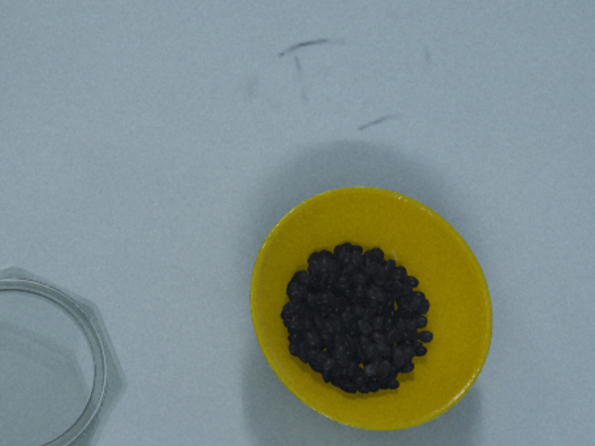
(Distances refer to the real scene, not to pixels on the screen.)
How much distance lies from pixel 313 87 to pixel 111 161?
14.8 cm

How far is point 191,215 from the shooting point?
0.871 m

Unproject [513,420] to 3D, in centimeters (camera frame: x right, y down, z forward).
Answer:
(13.7, 12.5, 88.0)

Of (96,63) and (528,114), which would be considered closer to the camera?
(96,63)

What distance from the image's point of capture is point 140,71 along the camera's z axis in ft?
2.942

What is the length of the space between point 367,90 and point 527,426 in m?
0.246

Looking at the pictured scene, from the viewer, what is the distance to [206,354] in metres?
0.843

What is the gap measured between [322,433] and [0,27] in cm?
32.7

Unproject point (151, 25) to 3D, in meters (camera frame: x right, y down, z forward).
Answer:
(-0.096, -0.129, 0.910)

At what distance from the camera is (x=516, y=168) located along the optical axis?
94.5 cm

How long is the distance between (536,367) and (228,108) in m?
0.260

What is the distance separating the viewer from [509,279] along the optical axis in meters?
0.914

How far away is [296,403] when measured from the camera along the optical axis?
0.847 metres

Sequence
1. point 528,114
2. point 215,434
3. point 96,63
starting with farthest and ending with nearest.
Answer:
point 528,114 → point 96,63 → point 215,434

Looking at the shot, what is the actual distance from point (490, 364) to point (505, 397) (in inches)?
0.91

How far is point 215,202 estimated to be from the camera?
87.9 centimetres

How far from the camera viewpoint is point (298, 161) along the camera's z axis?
35.58 inches

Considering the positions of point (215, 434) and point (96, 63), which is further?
point (96, 63)

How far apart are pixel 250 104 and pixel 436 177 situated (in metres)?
0.133

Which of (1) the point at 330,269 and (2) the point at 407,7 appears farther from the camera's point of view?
(2) the point at 407,7

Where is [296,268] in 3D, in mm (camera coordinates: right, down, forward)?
(-1, 28, 862)

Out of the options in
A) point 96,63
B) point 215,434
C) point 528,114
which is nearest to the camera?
point 215,434

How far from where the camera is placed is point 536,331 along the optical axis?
906mm
